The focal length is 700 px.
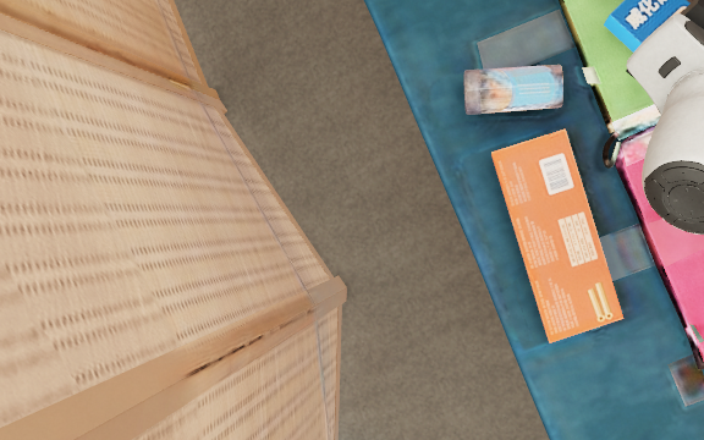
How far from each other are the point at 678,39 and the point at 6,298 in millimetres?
639

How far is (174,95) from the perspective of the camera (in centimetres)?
142.6

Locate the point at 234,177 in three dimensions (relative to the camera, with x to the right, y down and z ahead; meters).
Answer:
(-0.243, -0.087, 1.435)

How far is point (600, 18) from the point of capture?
83.9cm

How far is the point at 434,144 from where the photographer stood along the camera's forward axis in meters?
0.884

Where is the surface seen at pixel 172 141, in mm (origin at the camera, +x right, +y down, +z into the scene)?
(-322, -142, 1252)

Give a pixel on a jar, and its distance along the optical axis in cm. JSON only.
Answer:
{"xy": [538, 94], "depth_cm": 81.0}

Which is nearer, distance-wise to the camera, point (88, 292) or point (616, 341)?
point (88, 292)

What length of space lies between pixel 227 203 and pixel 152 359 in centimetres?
57.1

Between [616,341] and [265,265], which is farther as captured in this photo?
[265,265]

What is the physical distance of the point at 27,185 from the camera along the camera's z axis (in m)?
0.762

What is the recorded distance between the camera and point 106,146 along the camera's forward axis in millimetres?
1000

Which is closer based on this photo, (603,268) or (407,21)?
(603,268)

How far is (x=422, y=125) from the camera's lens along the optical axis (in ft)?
2.910

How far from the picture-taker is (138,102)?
1.224 metres

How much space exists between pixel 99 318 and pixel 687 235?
2.201 ft

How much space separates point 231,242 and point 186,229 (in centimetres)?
14.1

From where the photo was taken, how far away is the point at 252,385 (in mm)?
1031

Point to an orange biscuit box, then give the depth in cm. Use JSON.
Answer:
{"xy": [538, 191], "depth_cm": 81.7}
